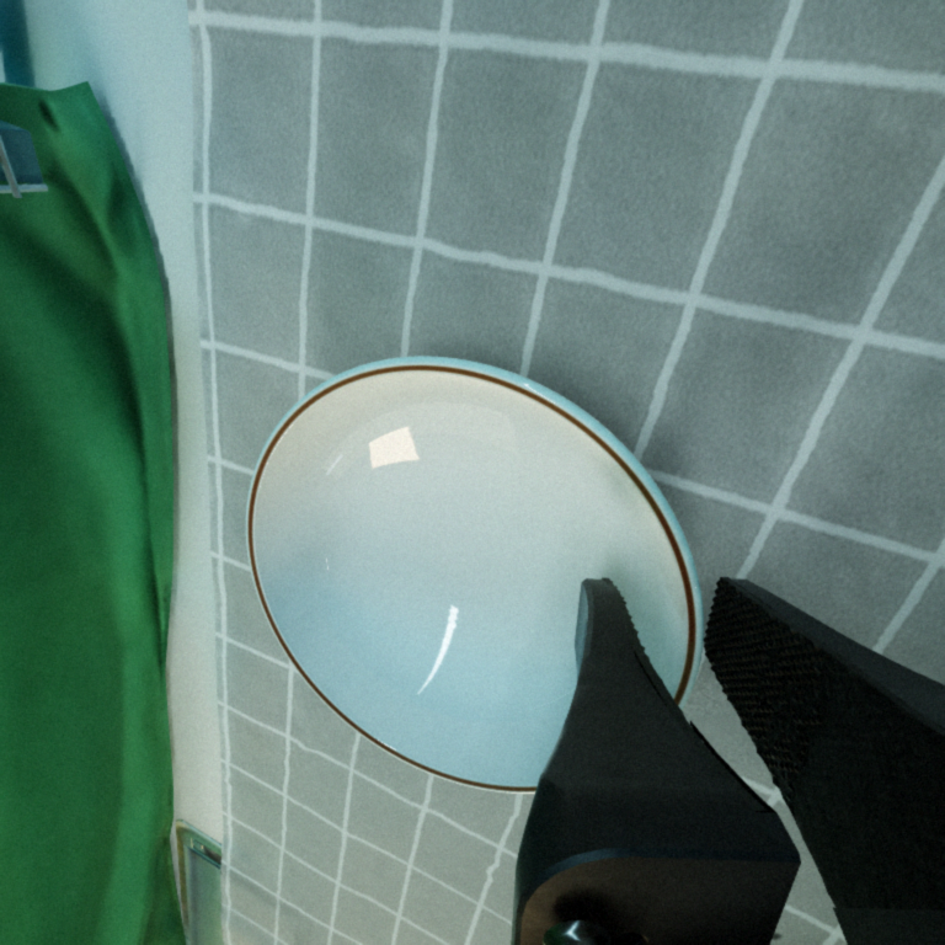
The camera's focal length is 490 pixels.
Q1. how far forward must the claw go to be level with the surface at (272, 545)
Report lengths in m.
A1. 0.032 meters

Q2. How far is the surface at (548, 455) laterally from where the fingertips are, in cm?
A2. Left by 2.5 centimeters

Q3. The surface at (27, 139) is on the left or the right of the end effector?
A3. Left

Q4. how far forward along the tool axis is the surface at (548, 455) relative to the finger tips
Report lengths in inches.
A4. 1.2 inches

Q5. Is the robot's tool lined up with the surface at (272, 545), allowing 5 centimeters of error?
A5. Nope

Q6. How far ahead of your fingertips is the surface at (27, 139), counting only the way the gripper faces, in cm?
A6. 6.4 centimeters

